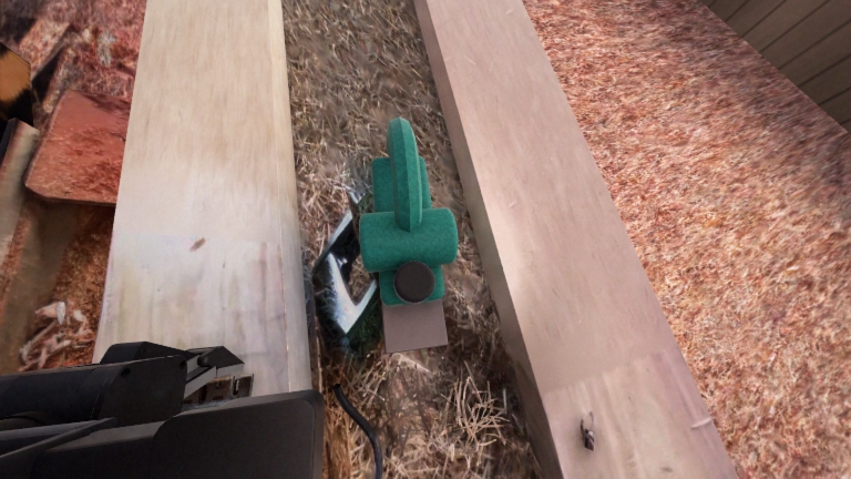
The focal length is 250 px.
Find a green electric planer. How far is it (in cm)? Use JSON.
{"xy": [408, 287], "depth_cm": 25.8}
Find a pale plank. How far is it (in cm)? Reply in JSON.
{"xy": [573, 322], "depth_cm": 28.9}
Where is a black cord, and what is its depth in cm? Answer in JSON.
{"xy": [372, 438], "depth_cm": 27.5}
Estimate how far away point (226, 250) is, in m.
0.28
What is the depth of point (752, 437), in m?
1.07
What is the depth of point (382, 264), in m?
0.28
